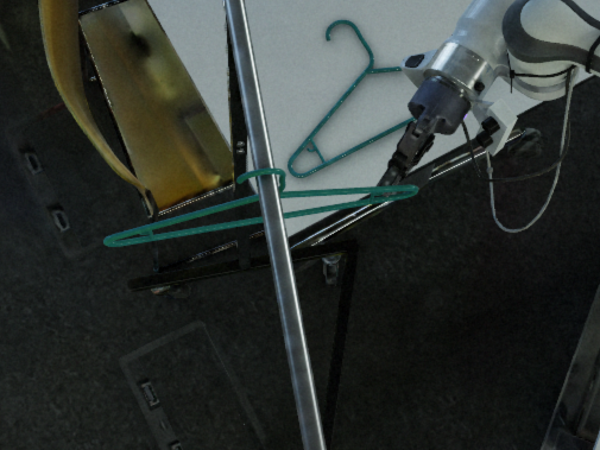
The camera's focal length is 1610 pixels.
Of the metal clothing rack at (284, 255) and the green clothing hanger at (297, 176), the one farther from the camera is the green clothing hanger.
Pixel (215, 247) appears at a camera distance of 3.54 metres.
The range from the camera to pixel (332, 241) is 3.56 metres.
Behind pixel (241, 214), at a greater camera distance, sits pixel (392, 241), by 0.61 metres.
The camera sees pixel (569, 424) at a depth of 3.30 metres.
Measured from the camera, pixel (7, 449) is 3.43 metres away.
